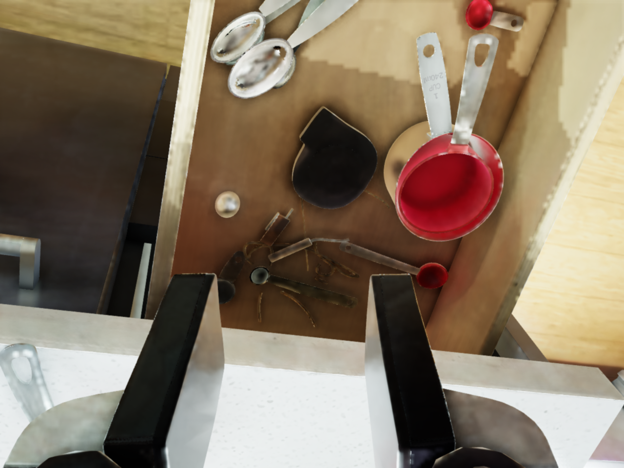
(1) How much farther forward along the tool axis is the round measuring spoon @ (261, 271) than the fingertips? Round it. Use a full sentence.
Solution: The round measuring spoon @ (261, 271) lies ahead of the gripper tips, along the gripper axis, by 33 cm.
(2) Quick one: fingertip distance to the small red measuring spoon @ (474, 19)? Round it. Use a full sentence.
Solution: The small red measuring spoon @ (474, 19) lies roughly 38 cm from the fingertips.
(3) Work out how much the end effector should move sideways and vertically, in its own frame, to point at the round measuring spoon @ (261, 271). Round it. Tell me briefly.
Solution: The gripper should go 4 cm left and 21 cm down.
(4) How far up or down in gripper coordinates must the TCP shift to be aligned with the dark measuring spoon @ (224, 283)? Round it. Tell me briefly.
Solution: The gripper should go 21 cm down.
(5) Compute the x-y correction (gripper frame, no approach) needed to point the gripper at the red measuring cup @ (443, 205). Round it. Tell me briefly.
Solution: Move 11 cm right and 15 cm down.
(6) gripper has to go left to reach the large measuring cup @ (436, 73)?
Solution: No.
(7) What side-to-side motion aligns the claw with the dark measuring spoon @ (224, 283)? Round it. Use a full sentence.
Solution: Centering the tool tip on the dark measuring spoon @ (224, 283) calls for a sideways translation of 7 cm left.
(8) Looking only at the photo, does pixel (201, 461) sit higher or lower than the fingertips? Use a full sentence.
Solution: In the photo, pixel (201, 461) appears lower than the fingertips.
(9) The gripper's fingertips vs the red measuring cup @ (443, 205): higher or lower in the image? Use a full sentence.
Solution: In the image, the gripper's fingertips appear lower than the red measuring cup @ (443, 205).
